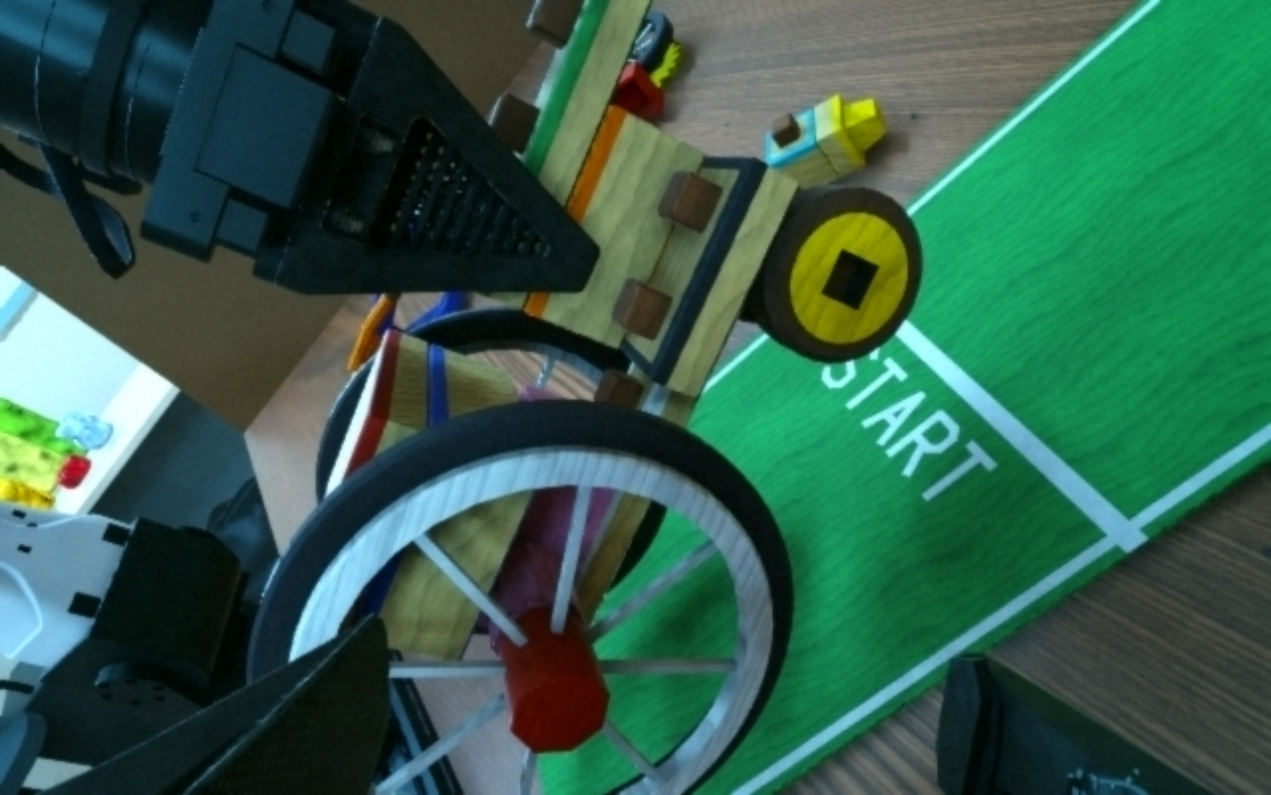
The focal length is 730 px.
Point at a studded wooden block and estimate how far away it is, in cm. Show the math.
Position in the image: (747, 201)
Endpoints: (644, 373), (747, 157)
Size in pixels = sqrt((747 - 644)**2 + (373 - 157)**2) = 239 px
True size ~ 6.3 cm
Depth = focal length * true size / size in pixels = 730 * 6.3 / 239 = 19.2 cm
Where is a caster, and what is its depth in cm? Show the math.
Position in the image: (868, 303)
Endpoints: (803, 357), (881, 193)
Size in pixels = sqrt((881 - 803)**2 + (357 - 193)**2) = 182 px
True size ~ 5.1 cm
Depth = focal length * true size / size in pixels = 730 * 5.1 / 182 = 20.5 cm
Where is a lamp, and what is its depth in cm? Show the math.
Position in the image: (848, 132)
Endpoints: (820, 147), (881, 112)
Size in pixels = sqrt((881 - 820)**2 + (147 - 112)**2) = 70 px
True size ~ 3.8 cm
Depth = focal length * true size / size in pixels = 730 * 3.8 / 70 = 39.6 cm
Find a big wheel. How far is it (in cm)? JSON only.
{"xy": [360, 509], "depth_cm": 17.0}
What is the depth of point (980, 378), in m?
0.30
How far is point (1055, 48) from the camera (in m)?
0.37
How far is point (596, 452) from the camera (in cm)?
17.8
